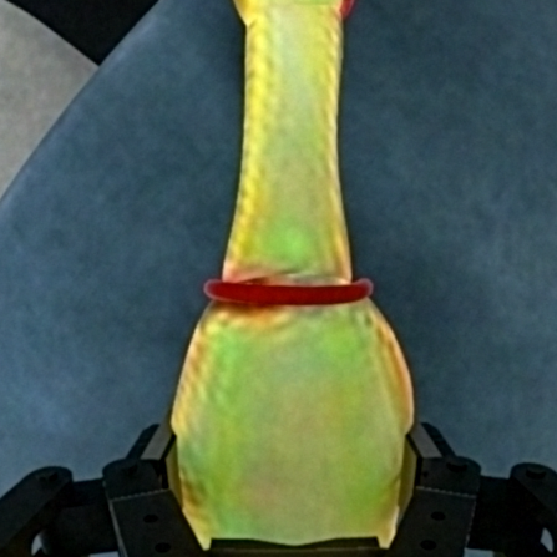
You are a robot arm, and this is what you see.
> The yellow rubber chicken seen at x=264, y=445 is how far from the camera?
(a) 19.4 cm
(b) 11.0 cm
(b)
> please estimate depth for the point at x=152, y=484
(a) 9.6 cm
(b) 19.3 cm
(a)
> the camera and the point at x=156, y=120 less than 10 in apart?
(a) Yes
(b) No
(a)
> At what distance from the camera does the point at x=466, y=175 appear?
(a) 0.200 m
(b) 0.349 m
(a)
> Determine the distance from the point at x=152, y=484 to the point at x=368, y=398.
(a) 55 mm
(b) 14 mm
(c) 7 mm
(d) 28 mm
(a)
